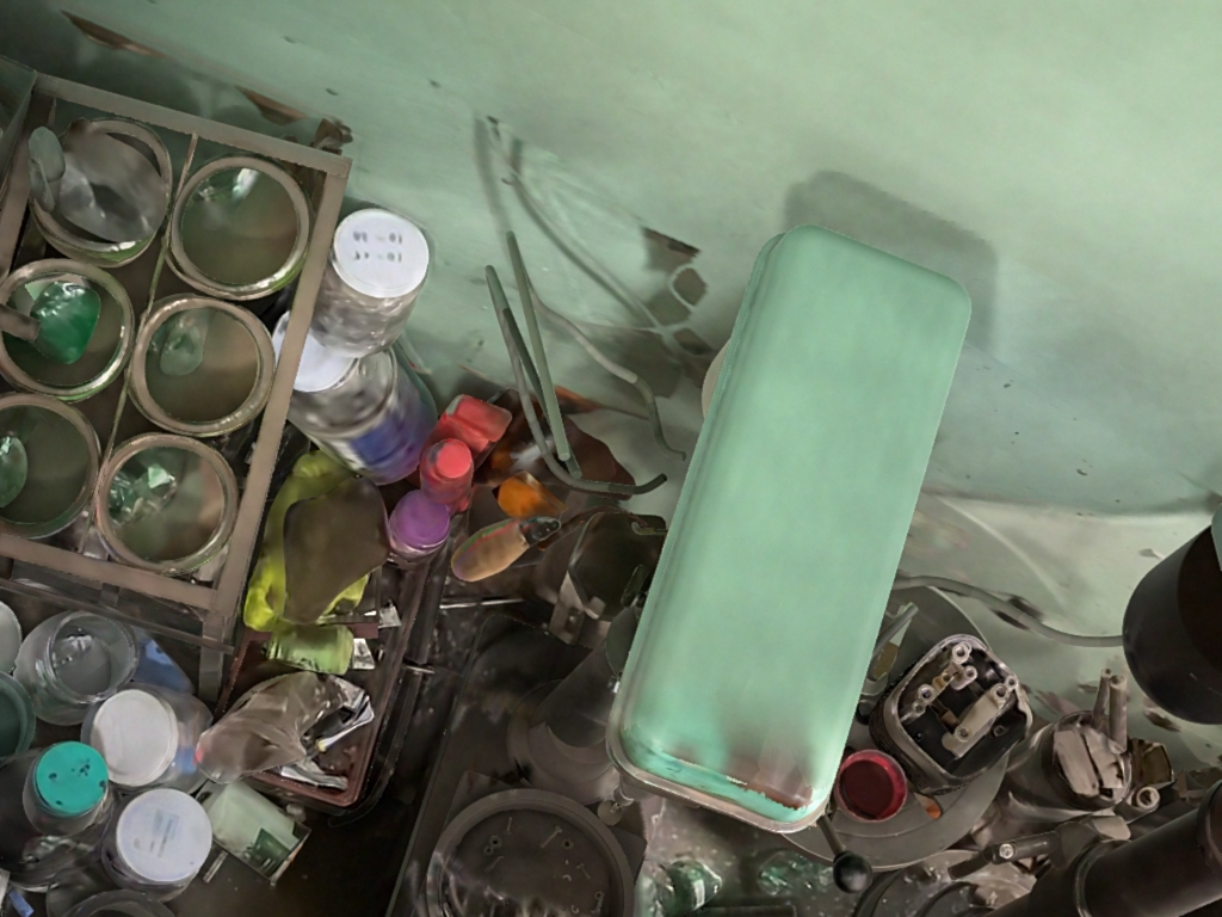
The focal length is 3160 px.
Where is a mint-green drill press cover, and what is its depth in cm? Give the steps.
Position in the image: (718, 660)
Opposite edges: (703, 805), (881, 249)
Apparent size = sqrt((881 - 703)^2 + (805 - 249)^2) = 584 px
Physical size ≈ 46.1 cm
Distance from the camera = focal length * physical size / apparent size = 3160 * 46.1 / 584 = 249.4 cm
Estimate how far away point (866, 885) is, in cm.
245.3
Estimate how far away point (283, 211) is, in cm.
288.5
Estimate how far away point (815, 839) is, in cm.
277.6
